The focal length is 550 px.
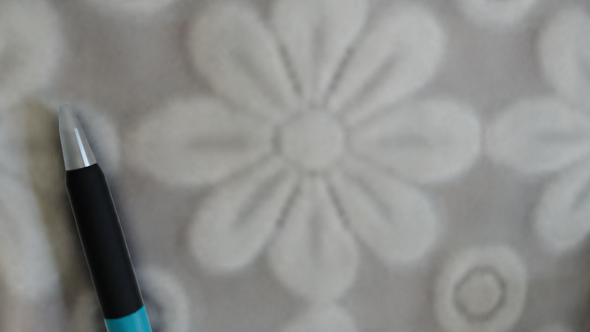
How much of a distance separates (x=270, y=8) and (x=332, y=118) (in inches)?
1.33

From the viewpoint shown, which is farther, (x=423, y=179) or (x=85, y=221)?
(x=423, y=179)

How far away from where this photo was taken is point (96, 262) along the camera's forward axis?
0.138m

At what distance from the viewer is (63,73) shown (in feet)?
0.452

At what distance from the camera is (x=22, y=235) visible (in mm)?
139

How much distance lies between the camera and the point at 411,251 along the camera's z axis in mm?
162

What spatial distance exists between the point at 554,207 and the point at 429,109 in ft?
0.172

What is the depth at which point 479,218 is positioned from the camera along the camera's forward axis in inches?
6.50

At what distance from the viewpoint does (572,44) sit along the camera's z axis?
0.527ft

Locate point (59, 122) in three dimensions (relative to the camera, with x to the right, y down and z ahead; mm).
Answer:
(-57, -11, 134)

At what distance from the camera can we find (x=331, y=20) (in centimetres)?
14.7

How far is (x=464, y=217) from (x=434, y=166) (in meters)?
0.019

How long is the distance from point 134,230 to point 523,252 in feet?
0.382

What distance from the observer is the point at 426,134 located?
157mm

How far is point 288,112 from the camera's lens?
0.489ft

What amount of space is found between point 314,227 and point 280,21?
58mm

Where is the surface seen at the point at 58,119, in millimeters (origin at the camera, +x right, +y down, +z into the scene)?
(-60, -12, 139)

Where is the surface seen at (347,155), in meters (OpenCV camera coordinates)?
(0.015, -0.003, 0.154)

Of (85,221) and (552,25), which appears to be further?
(552,25)

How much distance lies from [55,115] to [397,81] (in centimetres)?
9.1

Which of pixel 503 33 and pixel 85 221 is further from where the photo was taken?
pixel 503 33
